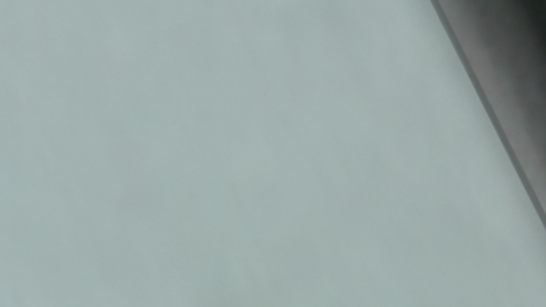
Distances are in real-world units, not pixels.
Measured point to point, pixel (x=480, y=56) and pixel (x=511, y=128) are 1.0 cm apart.
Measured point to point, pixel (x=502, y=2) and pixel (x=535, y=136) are 1.8 cm apart.
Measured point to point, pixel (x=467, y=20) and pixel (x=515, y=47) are 0.7 cm apart.
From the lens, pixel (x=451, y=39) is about 38.7 cm away.
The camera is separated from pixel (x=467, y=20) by 38.4 cm.
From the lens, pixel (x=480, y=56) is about 38.2 cm away.
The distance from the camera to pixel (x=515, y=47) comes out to 38.2 cm.
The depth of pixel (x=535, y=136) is 37.9 cm.
